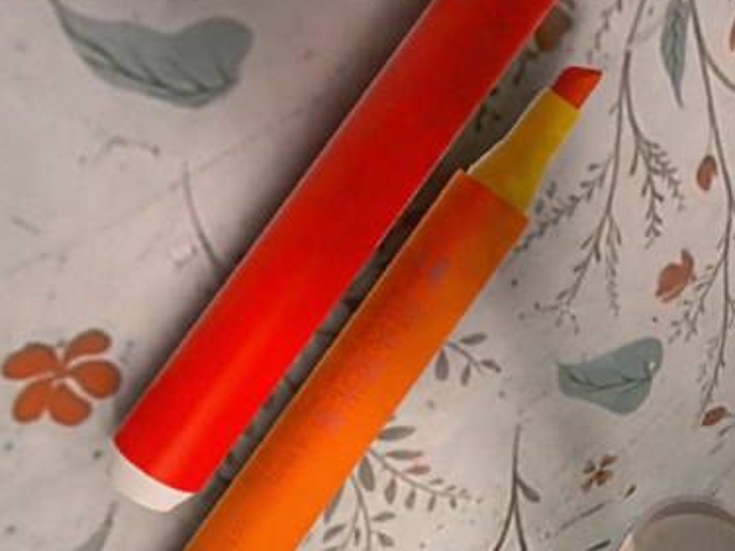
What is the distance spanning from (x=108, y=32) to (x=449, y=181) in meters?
0.065

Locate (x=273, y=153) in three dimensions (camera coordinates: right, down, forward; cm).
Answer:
(-1.3, -1.8, 18.8)

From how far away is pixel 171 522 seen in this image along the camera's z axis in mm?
211

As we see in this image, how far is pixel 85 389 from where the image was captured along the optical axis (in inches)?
7.47

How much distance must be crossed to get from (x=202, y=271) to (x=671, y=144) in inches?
3.87

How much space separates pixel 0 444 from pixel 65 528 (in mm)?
21

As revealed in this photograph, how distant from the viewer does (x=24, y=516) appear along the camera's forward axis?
195 mm

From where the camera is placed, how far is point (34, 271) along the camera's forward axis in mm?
176

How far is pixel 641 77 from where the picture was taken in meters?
0.223

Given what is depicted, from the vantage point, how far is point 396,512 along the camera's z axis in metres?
0.242

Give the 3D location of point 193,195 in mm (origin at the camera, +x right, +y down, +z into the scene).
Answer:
(-24, -12, 184)

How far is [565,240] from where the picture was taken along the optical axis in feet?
0.762

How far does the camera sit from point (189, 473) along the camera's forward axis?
7.30 inches

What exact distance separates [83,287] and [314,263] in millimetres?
32

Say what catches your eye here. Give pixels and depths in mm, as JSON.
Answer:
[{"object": "orange pen", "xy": [492, 216], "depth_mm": 197}, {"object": "red pen", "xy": [490, 28], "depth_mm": 178}]
